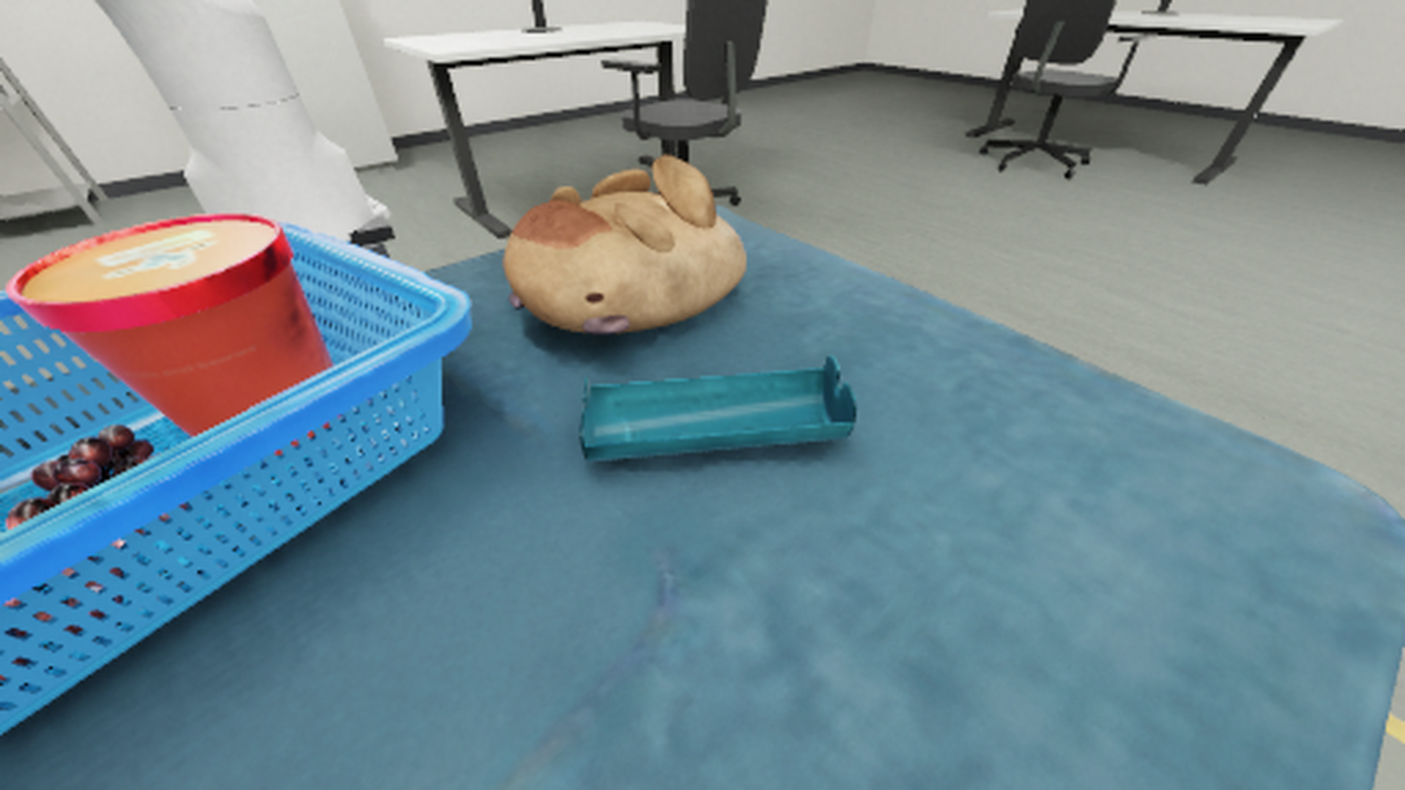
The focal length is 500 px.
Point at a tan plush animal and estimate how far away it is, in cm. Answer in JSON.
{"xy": [613, 259], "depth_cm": 37.7}
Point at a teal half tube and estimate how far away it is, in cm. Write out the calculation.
Position in the image: (772, 418)
Endpoints: (582, 421), (856, 396)
Apparent size = √((856 - 582)² + (421 - 396)²) = 275 px
True size ≈ 18.0 cm
Distance = focal length · true size / apparent size = 500 · 18.0 / 275 = 32.7 cm
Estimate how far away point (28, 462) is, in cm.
31.9
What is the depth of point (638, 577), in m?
0.270
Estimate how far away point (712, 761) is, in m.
0.207
